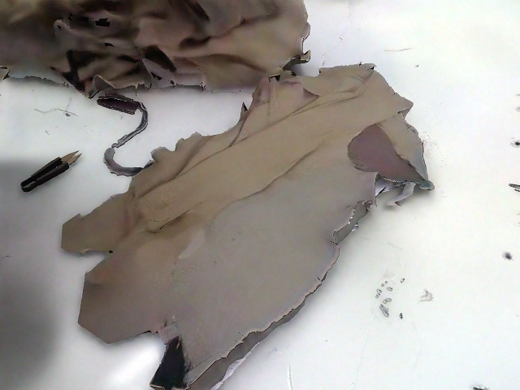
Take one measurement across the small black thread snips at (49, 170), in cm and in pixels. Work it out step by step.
True span: about 9.8 cm
Endpoints: (21, 187), (80, 153)
Span in pixels = sqrt((80 - 21)^2 + (187 - 153)^2) = 68 px
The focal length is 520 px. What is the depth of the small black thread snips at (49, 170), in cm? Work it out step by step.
Distance from the camera = focal length * true span / span in pixels = 520 * 9.8 / 68 = 74.9 cm
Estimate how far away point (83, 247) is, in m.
0.67
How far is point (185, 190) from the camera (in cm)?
71.8
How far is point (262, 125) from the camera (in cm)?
79.3
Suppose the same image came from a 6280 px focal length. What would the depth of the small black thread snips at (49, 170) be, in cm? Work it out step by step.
Distance from the camera = focal length * true span / span in pixels = 6280 * 9.8 / 68 = 905.1 cm
